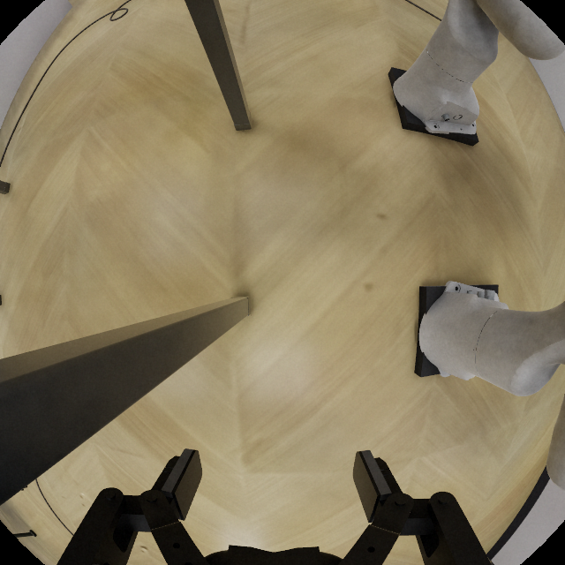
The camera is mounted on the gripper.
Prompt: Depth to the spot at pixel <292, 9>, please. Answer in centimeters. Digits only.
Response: 41.9

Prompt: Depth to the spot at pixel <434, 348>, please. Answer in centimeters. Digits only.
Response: 37.1

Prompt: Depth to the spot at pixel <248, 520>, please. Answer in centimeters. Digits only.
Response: 43.8

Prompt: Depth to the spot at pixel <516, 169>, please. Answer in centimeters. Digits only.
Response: 43.0

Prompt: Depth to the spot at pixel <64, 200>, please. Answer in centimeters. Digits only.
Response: 42.4

